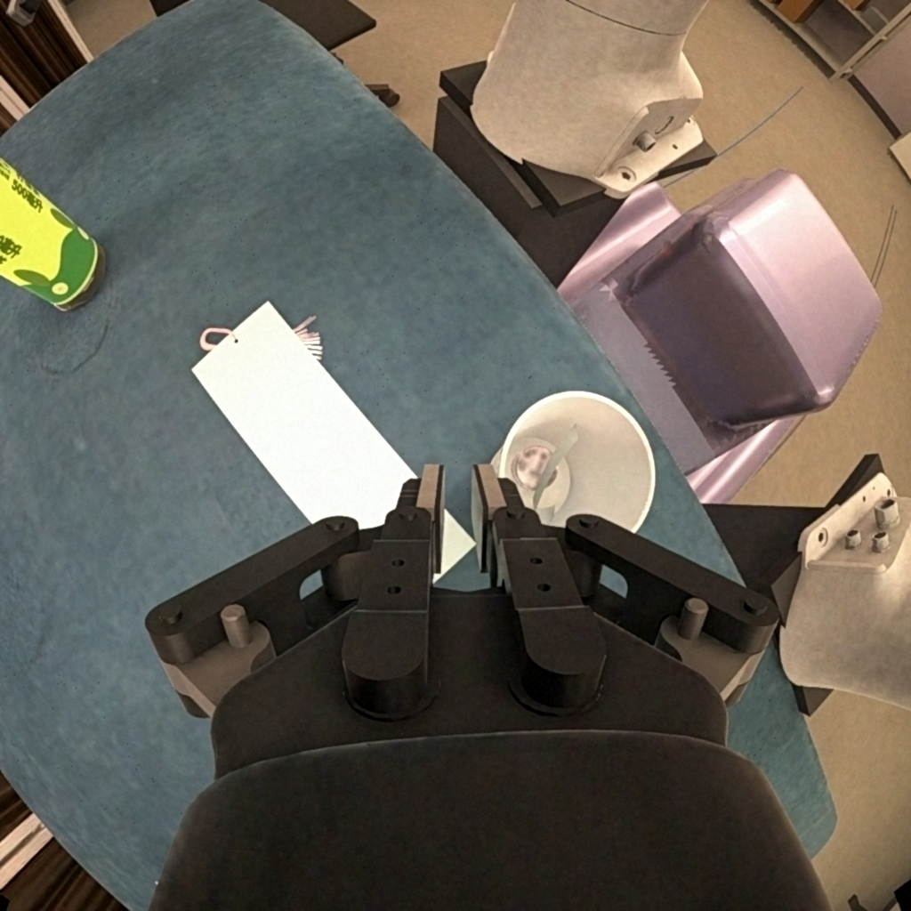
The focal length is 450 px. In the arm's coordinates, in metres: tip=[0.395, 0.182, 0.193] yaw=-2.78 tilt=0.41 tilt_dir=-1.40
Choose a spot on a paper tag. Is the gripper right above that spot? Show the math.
Paper tag: at (359, 485)
Going straight down, the gripper lands at: (436, 492)
Gap right in the image ≈ -0.048 m
Gap up in the image ≈ 0.004 m
Image right, in the arm's axes = (cos(yaw), sin(yaw)) = (cos(-2.78), sin(-2.78)) = (-0.935, -0.354)
Image up, in the arm's axes = (-sin(yaw), cos(yaw)) = (0.354, -0.935)
Move = gap right * image right + gap up * image up = -0.048 * (-0.935, -0.354) + 0.004 * (0.354, -0.935) = (0.046, 0.013) m
New position = tip + move = (0.395, 0.182) + (0.046, 0.013) = (0.441, 0.195) m
Length of the move = sqrt(0.046^2 + 0.013^2) = 0.048 m
Lined up (within 0.02 m)? 0.048 >= 0.02, so no
